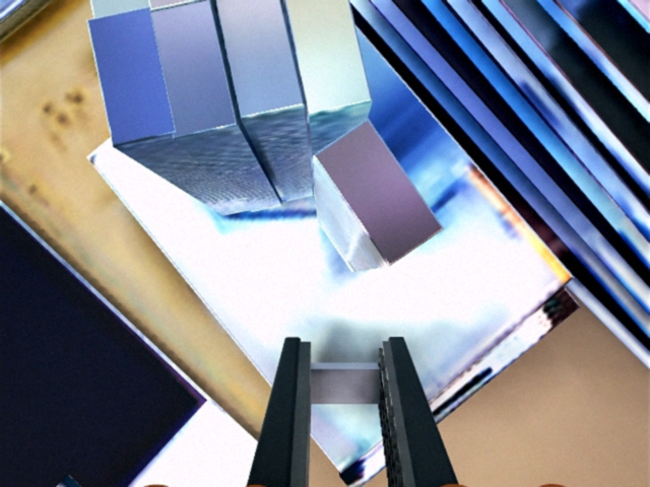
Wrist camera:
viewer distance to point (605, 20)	23.9 cm
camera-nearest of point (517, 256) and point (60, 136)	Point (517, 256)
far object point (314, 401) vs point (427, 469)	Point (314, 401)
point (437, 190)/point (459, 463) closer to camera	Point (437, 190)
